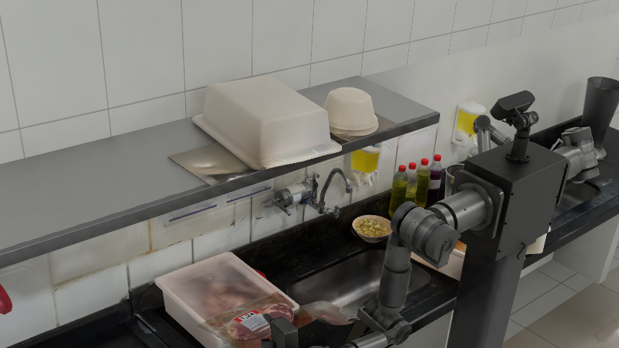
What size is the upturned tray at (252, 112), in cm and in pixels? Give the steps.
Real span ≈ 38.2 cm
Opposite edges: (207, 88), (317, 157)
Span in pixels = √((317 − 207)² + (157 − 88)²) = 130 px
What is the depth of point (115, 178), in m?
1.924
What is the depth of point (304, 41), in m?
2.462
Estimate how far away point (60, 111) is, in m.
1.977
